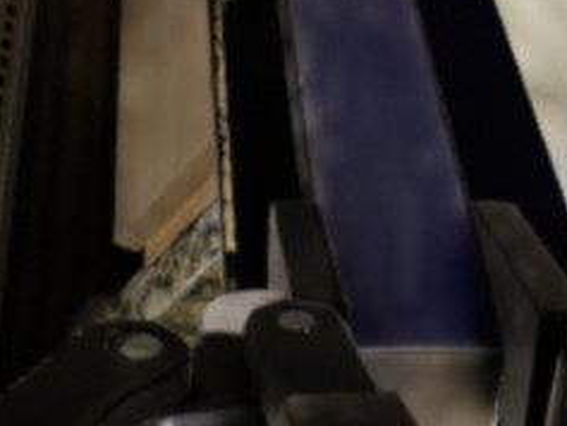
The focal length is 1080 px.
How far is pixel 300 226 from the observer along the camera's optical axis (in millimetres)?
157

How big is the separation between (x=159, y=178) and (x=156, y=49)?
0.402ft

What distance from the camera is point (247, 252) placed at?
206mm

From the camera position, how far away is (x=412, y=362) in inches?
5.85

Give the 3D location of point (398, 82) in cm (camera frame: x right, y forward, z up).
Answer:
(1.9, 18.5, 2.2)

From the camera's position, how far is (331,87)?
18.2 centimetres

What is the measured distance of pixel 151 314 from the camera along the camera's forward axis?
540mm

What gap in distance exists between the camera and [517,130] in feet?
0.772

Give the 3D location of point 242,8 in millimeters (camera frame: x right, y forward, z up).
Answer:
(-10, 255, 49)

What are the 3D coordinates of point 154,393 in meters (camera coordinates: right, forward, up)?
(-0.014, 0.114, -0.019)

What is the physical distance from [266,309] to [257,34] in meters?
0.132

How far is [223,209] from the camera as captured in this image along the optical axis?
0.792 feet

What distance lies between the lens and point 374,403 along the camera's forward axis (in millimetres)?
104

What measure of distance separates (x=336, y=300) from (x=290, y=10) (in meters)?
0.076

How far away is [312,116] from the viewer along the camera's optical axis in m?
0.178
